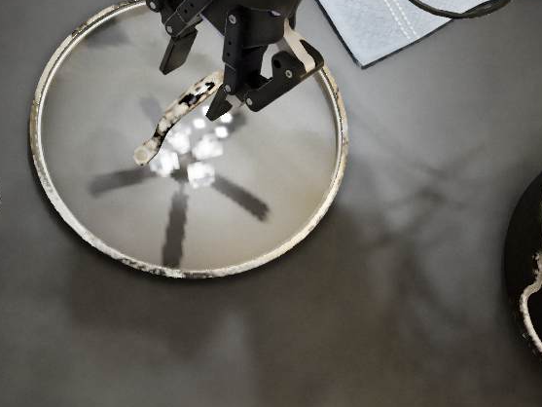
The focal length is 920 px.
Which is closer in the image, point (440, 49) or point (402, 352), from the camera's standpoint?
point (402, 352)

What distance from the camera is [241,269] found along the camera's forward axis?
27.68 inches

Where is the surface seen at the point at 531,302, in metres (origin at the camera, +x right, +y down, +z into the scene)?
(0.197, 0.075, 0.688)

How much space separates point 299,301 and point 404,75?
22.6 cm

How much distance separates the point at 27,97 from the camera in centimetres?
74.3

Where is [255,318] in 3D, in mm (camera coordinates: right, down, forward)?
(-12, 88, 704)

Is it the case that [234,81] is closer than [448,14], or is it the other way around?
[234,81]

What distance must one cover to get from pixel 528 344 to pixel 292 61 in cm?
31.8

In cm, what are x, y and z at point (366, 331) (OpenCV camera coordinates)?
(7.4, 10.0, 71.3)

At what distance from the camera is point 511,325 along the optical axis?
2.396 feet

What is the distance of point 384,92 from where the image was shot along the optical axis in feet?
2.589

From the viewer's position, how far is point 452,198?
76.3 centimetres

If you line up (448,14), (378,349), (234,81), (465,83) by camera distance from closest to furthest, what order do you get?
(234,81) < (448,14) < (378,349) < (465,83)

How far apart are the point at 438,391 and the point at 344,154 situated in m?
0.203

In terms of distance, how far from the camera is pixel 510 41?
82.6 cm

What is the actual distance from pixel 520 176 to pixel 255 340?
0.270 m

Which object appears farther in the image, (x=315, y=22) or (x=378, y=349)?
(x=315, y=22)

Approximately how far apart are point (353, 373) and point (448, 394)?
0.248 ft

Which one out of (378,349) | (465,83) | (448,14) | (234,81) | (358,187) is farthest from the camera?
(465,83)

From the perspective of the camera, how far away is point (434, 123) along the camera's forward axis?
0.785 meters

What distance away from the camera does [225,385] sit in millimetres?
684

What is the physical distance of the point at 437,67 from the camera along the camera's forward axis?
0.805m

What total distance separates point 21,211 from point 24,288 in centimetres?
6.1
